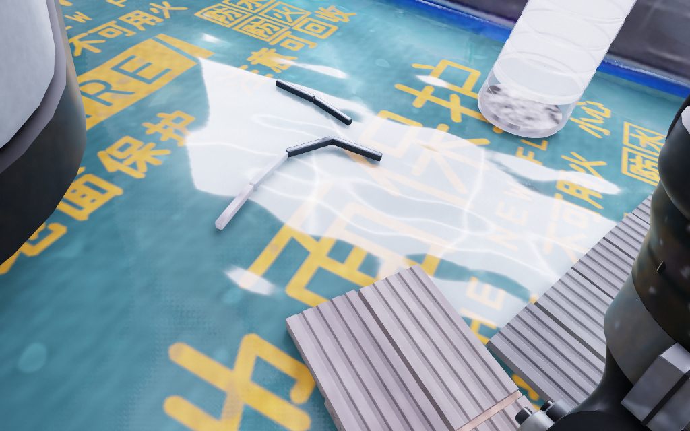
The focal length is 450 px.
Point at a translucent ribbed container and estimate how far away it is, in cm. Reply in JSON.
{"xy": [553, 60], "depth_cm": 37.0}
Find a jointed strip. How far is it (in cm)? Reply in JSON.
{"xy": [295, 151], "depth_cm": 37.6}
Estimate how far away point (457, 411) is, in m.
0.237
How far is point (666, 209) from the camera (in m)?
0.100
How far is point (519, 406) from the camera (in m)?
0.242
